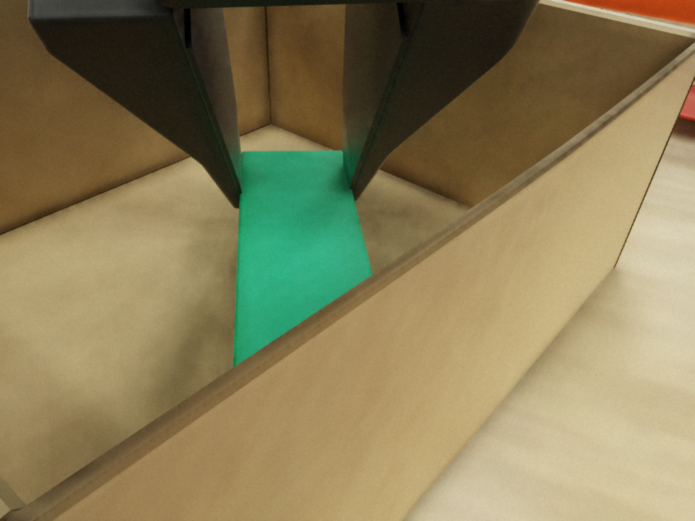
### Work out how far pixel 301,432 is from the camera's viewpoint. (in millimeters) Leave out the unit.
66

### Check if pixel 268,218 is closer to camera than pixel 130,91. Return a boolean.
false

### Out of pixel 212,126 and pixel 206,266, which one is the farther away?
pixel 206,266

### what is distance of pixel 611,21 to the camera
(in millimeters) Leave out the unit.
160

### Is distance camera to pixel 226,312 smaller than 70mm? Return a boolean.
false

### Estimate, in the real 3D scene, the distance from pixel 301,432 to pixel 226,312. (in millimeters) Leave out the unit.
101

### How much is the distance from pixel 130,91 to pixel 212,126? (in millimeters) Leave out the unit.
18

